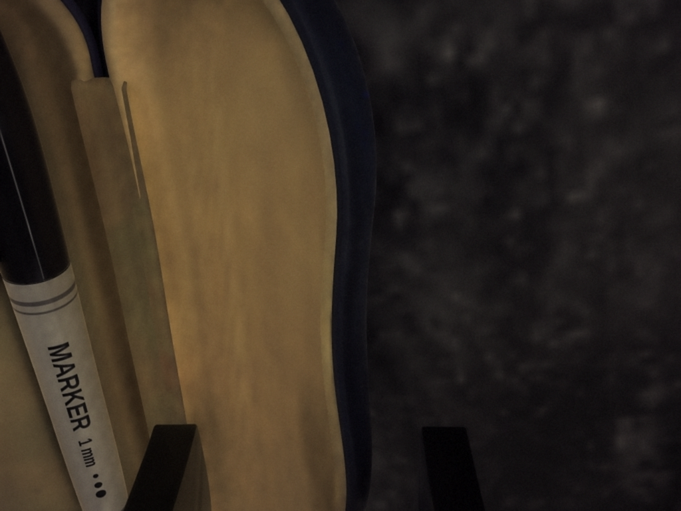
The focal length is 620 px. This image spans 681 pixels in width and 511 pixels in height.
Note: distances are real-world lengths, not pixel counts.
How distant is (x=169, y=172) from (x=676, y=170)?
3.84 inches

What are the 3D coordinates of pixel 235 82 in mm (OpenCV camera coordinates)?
(-18, -29, 104)

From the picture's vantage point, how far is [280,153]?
0.101 m

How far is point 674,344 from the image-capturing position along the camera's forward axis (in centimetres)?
13.9

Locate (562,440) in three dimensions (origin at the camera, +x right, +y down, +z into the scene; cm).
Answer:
(5.6, 4.7, 15.6)

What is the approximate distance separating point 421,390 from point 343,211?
9.2 cm

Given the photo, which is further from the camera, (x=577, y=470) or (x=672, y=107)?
(x=577, y=470)

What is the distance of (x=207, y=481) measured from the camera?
0.326ft

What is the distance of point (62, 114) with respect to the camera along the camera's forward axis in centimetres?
11.8

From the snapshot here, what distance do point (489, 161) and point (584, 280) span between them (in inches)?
1.38

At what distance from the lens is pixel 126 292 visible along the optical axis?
0.436ft

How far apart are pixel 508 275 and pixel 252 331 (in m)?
0.056

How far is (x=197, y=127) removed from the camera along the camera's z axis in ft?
0.379

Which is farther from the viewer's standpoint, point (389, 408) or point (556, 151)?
point (389, 408)

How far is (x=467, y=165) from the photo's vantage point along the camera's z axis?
12.2 cm

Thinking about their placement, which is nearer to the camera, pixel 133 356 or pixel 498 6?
pixel 498 6

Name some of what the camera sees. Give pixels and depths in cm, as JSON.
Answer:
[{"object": "marker", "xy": [66, 401], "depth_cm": 13.1}]

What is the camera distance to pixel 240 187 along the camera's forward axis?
11.5 centimetres
